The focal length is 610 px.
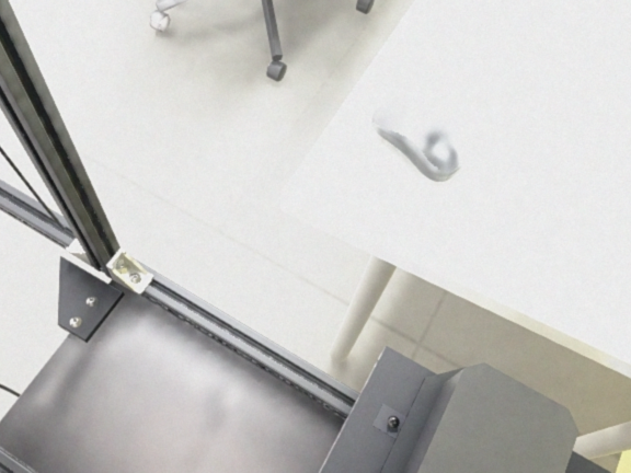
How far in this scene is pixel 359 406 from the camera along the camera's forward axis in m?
0.452

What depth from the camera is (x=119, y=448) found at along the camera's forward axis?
45.7cm

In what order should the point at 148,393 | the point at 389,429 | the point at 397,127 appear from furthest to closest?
the point at 397,127 → the point at 148,393 → the point at 389,429

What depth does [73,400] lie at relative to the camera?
1.538ft

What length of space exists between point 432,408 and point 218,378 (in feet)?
0.548

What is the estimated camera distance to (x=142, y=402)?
47.4cm

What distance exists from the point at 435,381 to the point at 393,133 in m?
0.256

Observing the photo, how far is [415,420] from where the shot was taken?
0.447 m

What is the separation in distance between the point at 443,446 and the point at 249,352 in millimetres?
163

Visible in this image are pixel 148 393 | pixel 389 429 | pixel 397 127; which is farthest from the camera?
pixel 397 127

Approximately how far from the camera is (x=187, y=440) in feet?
1.524

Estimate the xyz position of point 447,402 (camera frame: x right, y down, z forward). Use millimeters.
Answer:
(88, 111, 414)

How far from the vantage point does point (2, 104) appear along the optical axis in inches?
11.89

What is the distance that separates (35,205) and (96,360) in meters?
0.147

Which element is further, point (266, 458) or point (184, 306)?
point (184, 306)

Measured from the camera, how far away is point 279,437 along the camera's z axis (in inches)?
18.62

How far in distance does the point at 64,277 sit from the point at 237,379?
17.0 cm

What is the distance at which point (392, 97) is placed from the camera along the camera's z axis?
2.091 ft

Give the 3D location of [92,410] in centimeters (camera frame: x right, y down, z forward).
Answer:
(-17.3, 13.5, 46.7)

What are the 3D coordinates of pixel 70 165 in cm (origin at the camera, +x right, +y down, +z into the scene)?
(-15.0, -4.3, 36.6)

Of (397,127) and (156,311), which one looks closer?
(156,311)

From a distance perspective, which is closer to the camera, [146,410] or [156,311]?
[146,410]

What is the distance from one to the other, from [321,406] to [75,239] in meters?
0.250
